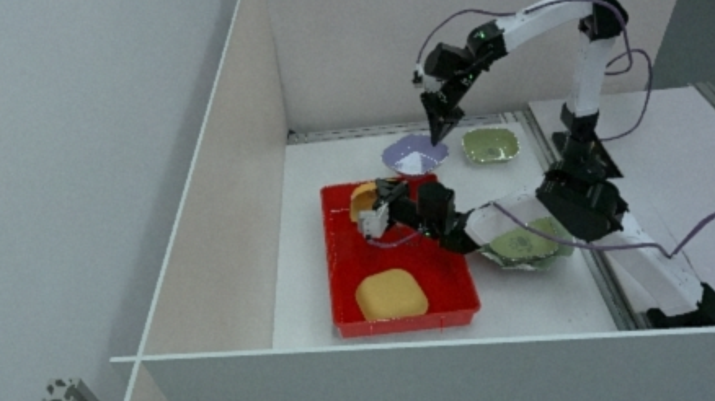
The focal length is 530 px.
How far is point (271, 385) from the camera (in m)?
0.509
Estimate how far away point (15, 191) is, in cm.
50.3
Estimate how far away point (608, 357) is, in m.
0.456
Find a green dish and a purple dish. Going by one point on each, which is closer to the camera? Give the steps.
Green dish: at (482, 142), depth ≈ 149.7 cm
Purple dish: at (407, 155), depth ≈ 133.7 cm
Compare the depths: 133.7 < 149.7
Answer: purple dish
